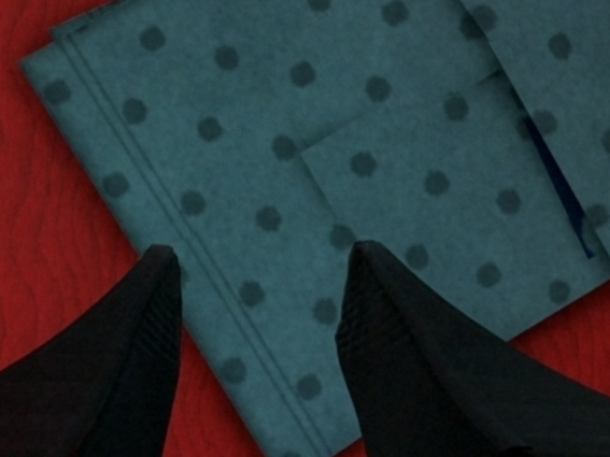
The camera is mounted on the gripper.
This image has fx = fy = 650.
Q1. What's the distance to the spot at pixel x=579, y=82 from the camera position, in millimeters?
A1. 223mm.

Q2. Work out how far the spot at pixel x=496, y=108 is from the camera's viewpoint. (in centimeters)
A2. 22.5cm.

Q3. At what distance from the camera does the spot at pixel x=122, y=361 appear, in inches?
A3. 2.9in.

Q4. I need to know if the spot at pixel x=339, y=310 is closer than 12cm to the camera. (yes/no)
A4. No.

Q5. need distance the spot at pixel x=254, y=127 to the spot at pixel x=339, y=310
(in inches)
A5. 2.7in.

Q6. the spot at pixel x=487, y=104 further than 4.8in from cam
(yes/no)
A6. Yes.

